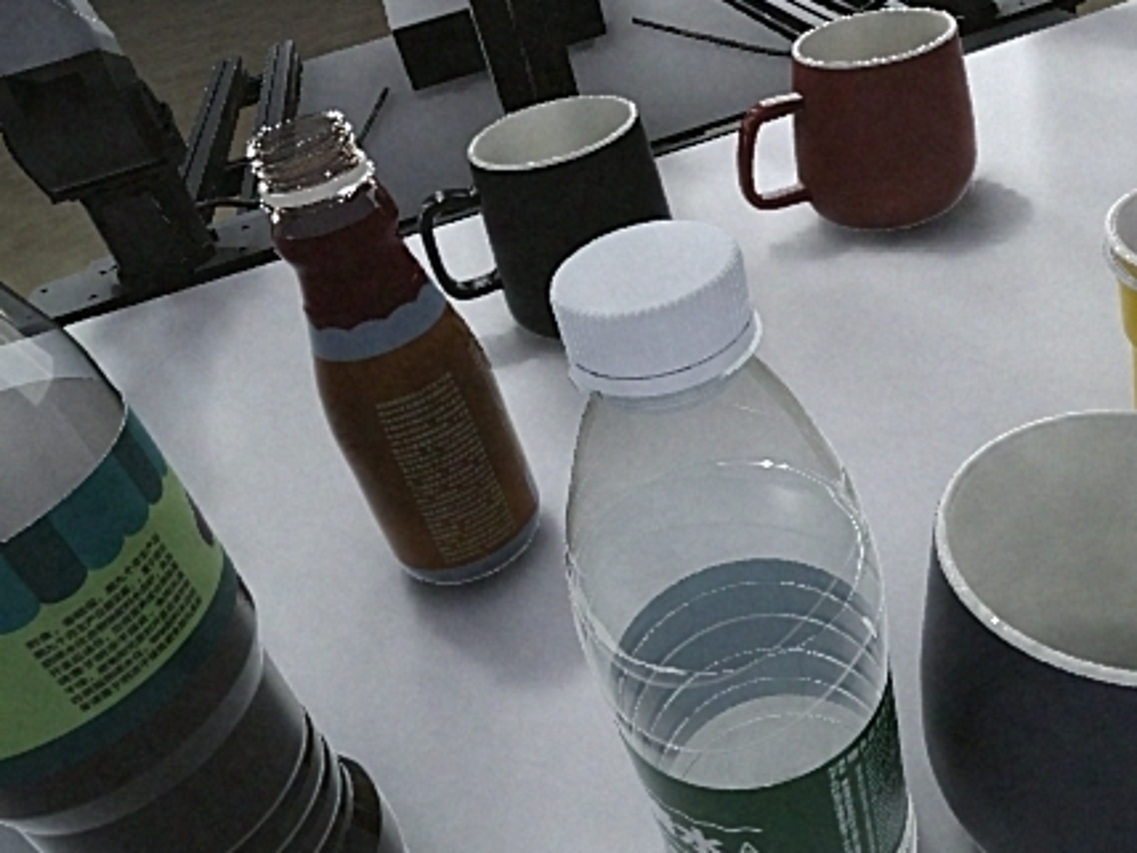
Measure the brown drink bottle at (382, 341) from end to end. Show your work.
True size ≈ 16.5 cm
Edges: (274, 125), (496, 569)
Size in pixels = √((496 - 274)² + (569 - 125)²) = 496 px
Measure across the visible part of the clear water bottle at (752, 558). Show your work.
True size ≈ 5.6 cm
Edges: (568, 583), (873, 542)
Size in pixels = √((873 - 568)² + (583 - 542)²) = 308 px
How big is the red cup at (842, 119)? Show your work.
True size ≈ 11.4 cm
Edges: (741, 119), (974, 119)
Size in pixels = 974 - 741 = 233 px
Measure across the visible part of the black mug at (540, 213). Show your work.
True size ≈ 12.5 cm
Edges: (462, 300), (636, 109)
Size in pixels = √((636 - 462)² + (300 - 109)²) = 258 px
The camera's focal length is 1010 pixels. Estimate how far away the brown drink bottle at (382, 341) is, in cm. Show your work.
Distance from the camera = focal length × true size / size in pixels = 1010 × 16.5 / 496 = 33.6 cm
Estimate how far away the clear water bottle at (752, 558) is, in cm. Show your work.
Distance from the camera = focal length × true size / size in pixels = 1010 × 5.6 / 308 = 18.4 cm
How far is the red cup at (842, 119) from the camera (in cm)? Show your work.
Distance from the camera = focal length × true size / size in pixels = 1010 × 11.4 / 233 = 49.4 cm
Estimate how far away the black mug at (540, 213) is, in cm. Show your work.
Distance from the camera = focal length × true size / size in pixels = 1010 × 12.5 / 258 = 48.9 cm
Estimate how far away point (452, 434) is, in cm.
33.2
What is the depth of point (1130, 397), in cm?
37.4
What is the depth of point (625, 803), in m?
0.280
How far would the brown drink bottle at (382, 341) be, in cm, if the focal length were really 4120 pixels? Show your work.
Distance from the camera = focal length × true size / size in pixels = 4120 × 16.5 / 496 = 137.1 cm
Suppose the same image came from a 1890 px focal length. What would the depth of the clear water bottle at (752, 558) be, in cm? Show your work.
Distance from the camera = focal length × true size / size in pixels = 1890 × 5.6 / 308 = 34.4 cm
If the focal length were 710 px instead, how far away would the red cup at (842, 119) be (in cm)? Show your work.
Distance from the camera = focal length × true size / size in pixels = 710 × 11.4 / 233 = 34.7 cm
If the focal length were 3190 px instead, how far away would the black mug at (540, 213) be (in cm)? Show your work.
Distance from the camera = focal length × true size / size in pixels = 3190 × 12.5 / 258 = 154.6 cm
